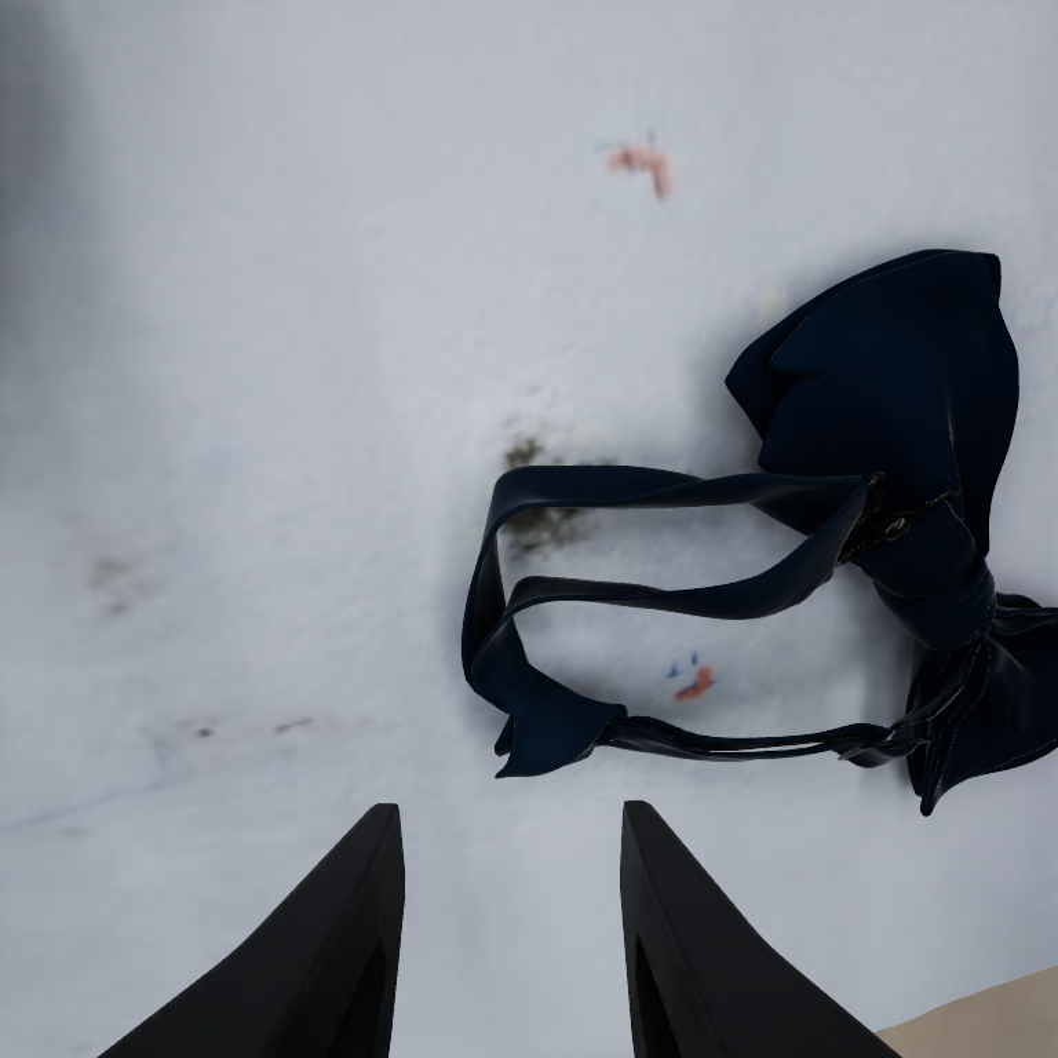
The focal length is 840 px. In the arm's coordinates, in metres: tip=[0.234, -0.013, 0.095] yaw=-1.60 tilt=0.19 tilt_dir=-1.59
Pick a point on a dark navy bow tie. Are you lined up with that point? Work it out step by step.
Dark navy bow tie: pixel (882, 441)
Spot straight below the gripper: (473, 677)
Gap right in the picture ~ 0.068 m
Gap up in the picture ~ 0.036 m
Picture right, in the arm's axes = (cos(yaw), sin(yaw)) = (cos(-1.60), sin(-1.60)) = (-0.029, -1.000)
Picture up, in the arm's axes = (-sin(yaw), cos(yaw)) = (1.000, -0.029)
Move = gap right * picture right + gap up * picture up = 0.068 * (-0.029, -1.000) + 0.036 * (1.000, -0.029) = (0.034, -0.069) m
New position = tip + move = (0.234, -0.013) + (0.034, -0.069) = (0.268, -0.082) m
Distance to move = sqrt(0.034**2 + (-0.069)**2) = 0.077 m
Lined up (within 0.02 m)? 0.077 >= 0.02, so no
